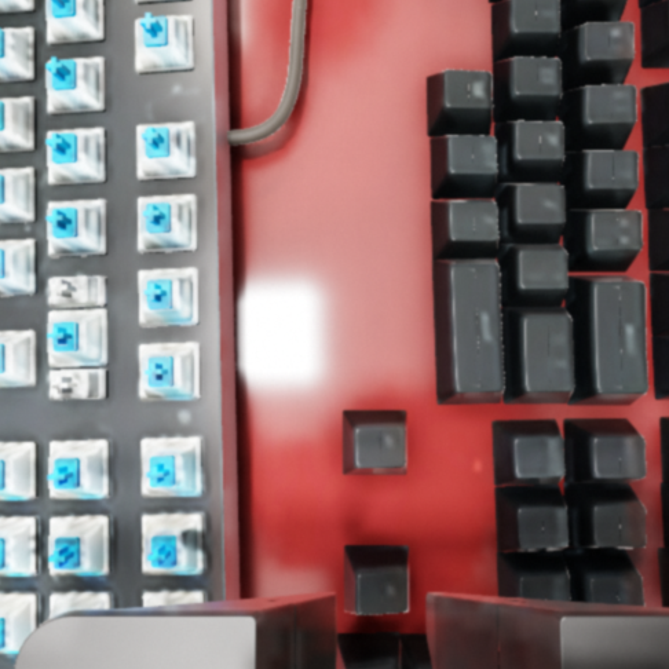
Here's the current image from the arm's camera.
> please estimate depth for the black keycap seen at (521, 453)
In centimetres, please. Reply in plain English.
Judging by eye, the black keycap seen at (521, 453) is 14.3 cm from the camera.
> Depth to pixel (271, 208), please. In centimetres, please. Reply in plain English.
Looking through the camera, pixel (271, 208) is about 16.0 cm away.
> Find the depth of pixel (609, 19). In centimetres, please. Reply in plain English.
Judging by eye, pixel (609, 19) is 15.4 cm from the camera.
> Roughly how far is pixel (549, 222) from the black keycap seen at (521, 453) in the actual scene? In centimetres, please. Reply in plain English.
The Euclidean distance from pixel (549, 222) to the black keycap seen at (521, 453) measures 6.4 cm.
> How far are pixel (271, 208) and pixel (320, 65) from each other? In centimetres, please. Reply in plain English.
The vector from pixel (271, 208) to pixel (320, 65) has a length of 4.5 cm.
> From the camera, how far is pixel (547, 156)? In centimetres, please. Reply in plain English.
Looking through the camera, pixel (547, 156) is about 14.8 cm away.
> the depth at pixel (549, 222)? In centimetres, please. Reply in plain English.
Pixel (549, 222) is at a depth of 14.7 cm.
> Find the real distance, not the image one, between pixel (547, 156) and pixel (489, 538). In centimetres, please. Reply in plain English.
distance from pixel (547, 156) to pixel (489, 538) is roughly 10.8 cm
